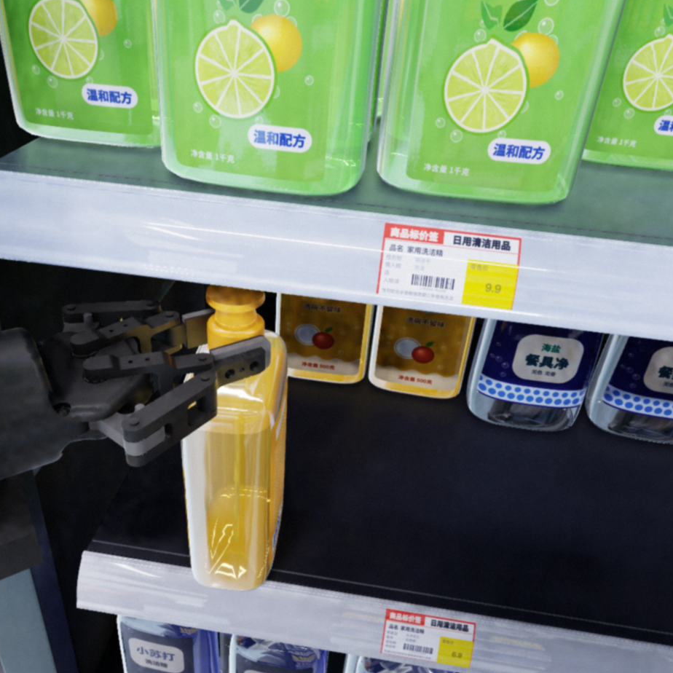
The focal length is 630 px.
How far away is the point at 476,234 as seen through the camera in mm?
301

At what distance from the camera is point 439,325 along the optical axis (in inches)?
24.20

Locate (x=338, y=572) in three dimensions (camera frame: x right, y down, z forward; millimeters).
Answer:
(1, 180, 485)

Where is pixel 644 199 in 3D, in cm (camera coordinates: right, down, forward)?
(17.3, -7.7, 35.1)

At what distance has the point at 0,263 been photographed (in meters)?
0.41

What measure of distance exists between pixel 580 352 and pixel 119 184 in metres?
0.44

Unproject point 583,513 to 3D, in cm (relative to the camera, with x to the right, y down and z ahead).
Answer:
(21.6, 15.5, 55.2)

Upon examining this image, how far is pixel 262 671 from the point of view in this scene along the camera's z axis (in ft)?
1.74

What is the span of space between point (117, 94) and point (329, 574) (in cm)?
36.3

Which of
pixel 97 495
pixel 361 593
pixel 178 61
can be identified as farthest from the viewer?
pixel 97 495

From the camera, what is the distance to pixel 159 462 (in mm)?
565

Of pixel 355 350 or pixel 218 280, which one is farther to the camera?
pixel 355 350

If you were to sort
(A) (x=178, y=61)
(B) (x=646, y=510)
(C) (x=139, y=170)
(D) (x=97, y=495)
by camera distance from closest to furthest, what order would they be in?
1. (A) (x=178, y=61)
2. (C) (x=139, y=170)
3. (B) (x=646, y=510)
4. (D) (x=97, y=495)

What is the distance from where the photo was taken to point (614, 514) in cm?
55.4

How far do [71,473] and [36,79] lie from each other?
0.36 meters

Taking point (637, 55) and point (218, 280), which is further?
point (637, 55)

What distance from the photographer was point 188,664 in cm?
55.6

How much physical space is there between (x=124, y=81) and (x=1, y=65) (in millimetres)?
106

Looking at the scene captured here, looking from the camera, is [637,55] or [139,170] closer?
[139,170]

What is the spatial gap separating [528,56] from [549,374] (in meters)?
0.37

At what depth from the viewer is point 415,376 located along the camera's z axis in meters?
0.65

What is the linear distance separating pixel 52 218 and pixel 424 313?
378 millimetres

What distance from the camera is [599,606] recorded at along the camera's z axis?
1.567ft
